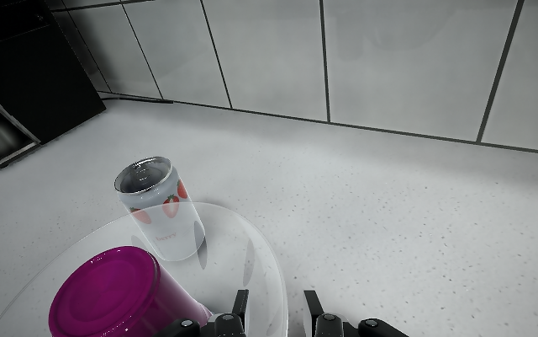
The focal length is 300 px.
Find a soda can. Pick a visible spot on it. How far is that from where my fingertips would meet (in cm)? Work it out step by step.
Where the fingertips would meet: pixel (276, 305), depth ~ 18.7 cm
Soda can: pixel (151, 177), depth ~ 27.5 cm
Ahead = object depth - fingertip depth = 27.5 - 18.7 = 8.8 cm
Right of the fingertips ~ -11.3 cm
Down from the fingertips ~ -7.7 cm
Distance = sqrt(ahead**2 + right**2 + down**2) = sqrt(8.8**2 + (-11.3)**2 + (-7.7)**2) = 16.3 cm
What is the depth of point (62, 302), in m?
0.163
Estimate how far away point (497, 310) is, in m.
0.234
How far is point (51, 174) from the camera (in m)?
0.517
